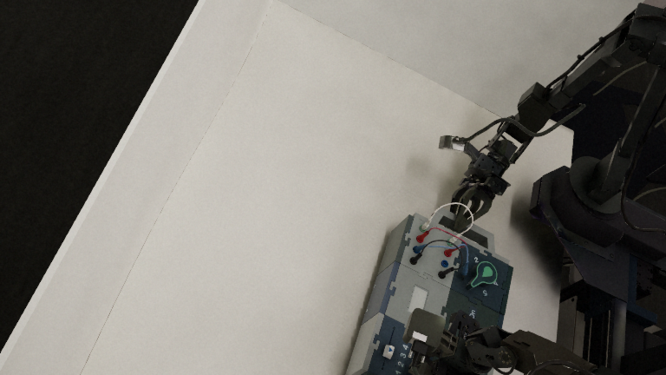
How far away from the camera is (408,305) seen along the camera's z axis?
1162 millimetres

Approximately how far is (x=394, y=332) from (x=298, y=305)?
0.168m

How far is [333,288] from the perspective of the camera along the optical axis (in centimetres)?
121.7

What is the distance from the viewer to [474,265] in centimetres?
124.9

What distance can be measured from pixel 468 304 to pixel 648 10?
1.806 ft

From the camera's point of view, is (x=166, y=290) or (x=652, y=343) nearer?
(x=166, y=290)

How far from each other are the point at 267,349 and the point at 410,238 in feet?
1.025

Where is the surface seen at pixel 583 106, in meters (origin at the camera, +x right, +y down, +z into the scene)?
(0.424, -0.137, 1.184)

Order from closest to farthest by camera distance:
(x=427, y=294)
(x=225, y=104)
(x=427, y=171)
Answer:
(x=427, y=294), (x=225, y=104), (x=427, y=171)

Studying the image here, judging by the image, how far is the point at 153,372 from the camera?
104.5cm

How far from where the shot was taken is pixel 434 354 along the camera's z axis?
1.049 meters

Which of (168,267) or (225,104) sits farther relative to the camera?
(225,104)

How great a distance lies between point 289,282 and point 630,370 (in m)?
0.609

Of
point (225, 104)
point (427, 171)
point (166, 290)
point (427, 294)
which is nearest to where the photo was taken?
point (166, 290)

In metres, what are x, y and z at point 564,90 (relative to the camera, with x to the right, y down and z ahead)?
(0.392, -0.163, 1.181)

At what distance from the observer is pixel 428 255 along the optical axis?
122.2 centimetres

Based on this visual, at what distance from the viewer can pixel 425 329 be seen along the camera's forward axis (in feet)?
3.164

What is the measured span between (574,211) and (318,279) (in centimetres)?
49.7

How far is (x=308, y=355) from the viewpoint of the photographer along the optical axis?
1146 millimetres

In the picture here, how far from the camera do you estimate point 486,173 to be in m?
1.253

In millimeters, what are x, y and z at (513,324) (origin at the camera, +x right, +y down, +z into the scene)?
(342, 258, 1322)

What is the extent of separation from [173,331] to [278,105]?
487 millimetres
